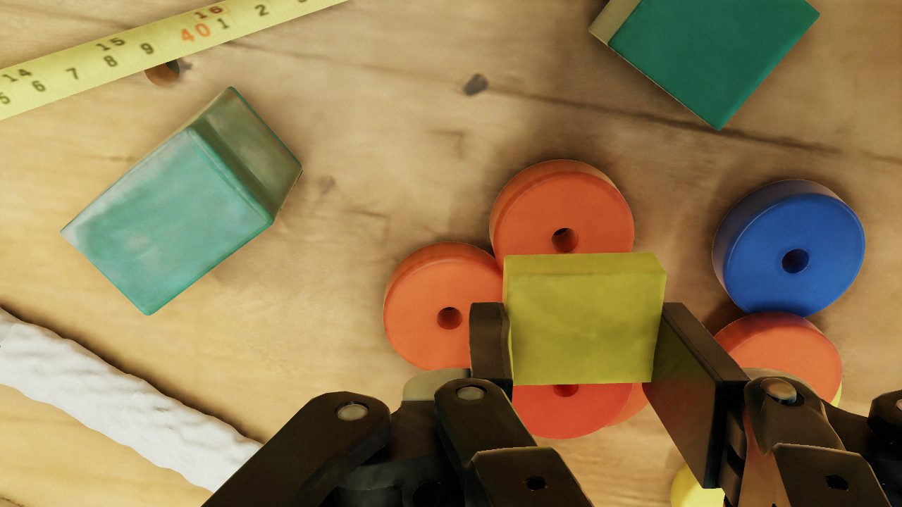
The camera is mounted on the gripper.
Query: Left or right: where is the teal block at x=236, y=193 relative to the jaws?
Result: Left, as far as I can tell.
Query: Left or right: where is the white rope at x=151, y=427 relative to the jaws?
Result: Left, as far as I can tell.
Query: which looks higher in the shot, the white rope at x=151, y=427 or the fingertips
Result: In the shot, the fingertips appear higher than the white rope at x=151, y=427.
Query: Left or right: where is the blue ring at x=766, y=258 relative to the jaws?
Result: Right, as far as I can tell.
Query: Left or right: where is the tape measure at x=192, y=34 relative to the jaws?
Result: Left, as far as I can tell.
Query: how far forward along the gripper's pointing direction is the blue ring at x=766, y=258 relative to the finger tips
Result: Looks like 38 millimetres.
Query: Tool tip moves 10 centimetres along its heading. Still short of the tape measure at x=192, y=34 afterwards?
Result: no
